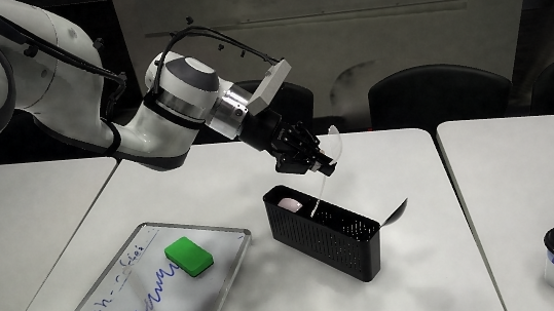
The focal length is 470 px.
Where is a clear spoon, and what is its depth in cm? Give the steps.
Location: (336, 141)
Endpoints: (334, 126), (336, 163)
Span in pixels = √((336 - 334)² + (163 - 126)²) = 37 px
Real span ≈ 6.3 cm
Distance = focal length · real span / span in pixels = 470 · 6.3 / 37 = 80.0 cm
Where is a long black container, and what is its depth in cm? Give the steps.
Location: (330, 230)
Endpoints: (263, 201), (380, 256)
Span in pixels = √((380 - 263)² + (256 - 201)²) = 129 px
Real span ≈ 26.3 cm
Distance = focal length · real span / span in pixels = 470 · 26.3 / 129 = 95.8 cm
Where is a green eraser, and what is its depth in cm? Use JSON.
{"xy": [183, 257], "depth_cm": 97.1}
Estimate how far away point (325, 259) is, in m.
0.955
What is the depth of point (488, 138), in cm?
130.1
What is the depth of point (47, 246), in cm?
110.1
